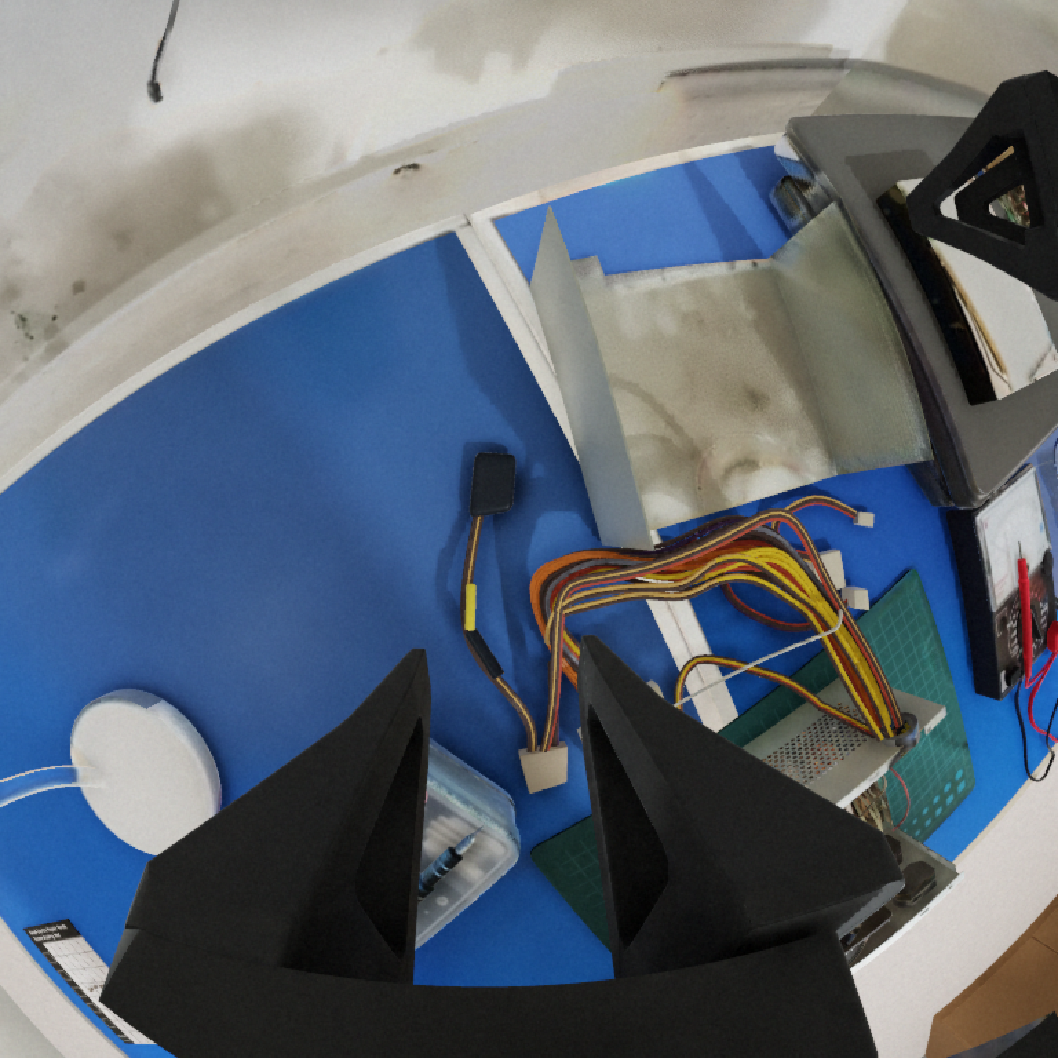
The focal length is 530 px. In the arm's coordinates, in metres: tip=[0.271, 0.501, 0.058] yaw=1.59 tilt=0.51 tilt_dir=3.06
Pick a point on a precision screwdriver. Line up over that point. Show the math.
Precision screwdriver: pixel (434, 871)
Where the gripper would land: (486, 592)
Offset right in the image ~ -0.026 m
Offset up in the image ~ -0.114 m
Image right, in the arm's axes = (cos(yaw), sin(yaw)) = (cos(1.59), sin(1.59)) = (-0.019, 1.000)
Image up, in the arm's axes = (-sin(yaw), cos(yaw)) = (-1.000, -0.019)
Move = offset right * image right + offset up * image up = -0.026 * (-0.019, 1.000) + (-0.114) * (-1.000, -0.019) = (0.114, -0.024) m
Target = tip + move = (0.271, 0.501) + (0.114, -0.024) = (0.385, 0.477) m
Distance to move = sqrt(0.114**2 + (-0.024)**2) = 0.116 m
Lined up before the move (within 0.02 m)? 0.116 >= 0.02, so no
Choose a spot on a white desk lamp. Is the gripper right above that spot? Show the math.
White desk lamp: pixel (148, 787)
Where the gripper would land: (486, 592)
Offset right in the image ~ -0.184 m
Offset up in the image ~ -0.103 m
Image right, in the arm's axes = (cos(yaw), sin(yaw)) = (cos(1.59), sin(1.59)) = (-0.019, 1.000)
Image up, in the arm's axes = (-sin(yaw), cos(yaw)) = (-1.000, -0.019)
Move = offset right * image right + offset up * image up = -0.184 * (-0.019, 1.000) + (-0.103) * (-1.000, -0.019) = (0.106, -0.182) m
Target = tip + move = (0.271, 0.501) + (0.106, -0.182) = (0.377, 0.319) m
Distance to move = sqrt(0.106**2 + (-0.182)**2) = 0.211 m
Lined up (within 0.02 m)? 0.211 >= 0.02, so no
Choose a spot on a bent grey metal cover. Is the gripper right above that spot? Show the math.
Bent grey metal cover: pixel (683, 378)
Where the gripper would land: (486, 592)
Offset right in the image ~ 0.102 m
Offset up in the image ~ 0.107 m
Image right, in the arm's axes = (cos(yaw), sin(yaw)) = (cos(1.59), sin(1.59)) = (-0.019, 1.000)
Image up, in the arm's axes = (-sin(yaw), cos(yaw)) = (-1.000, -0.019)
Move = offset right * image right + offset up * image up = 0.102 * (-0.019, 1.000) + 0.107 * (-1.000, -0.019) = (-0.109, 0.100) m
Target = tip + move = (0.271, 0.501) + (-0.109, 0.100) = (0.162, 0.601) m
Distance to move = sqrt((-0.109)**2 + 0.100**2) = 0.148 m
Lined up (within 0.02 m)? 0.148 >= 0.02, so no
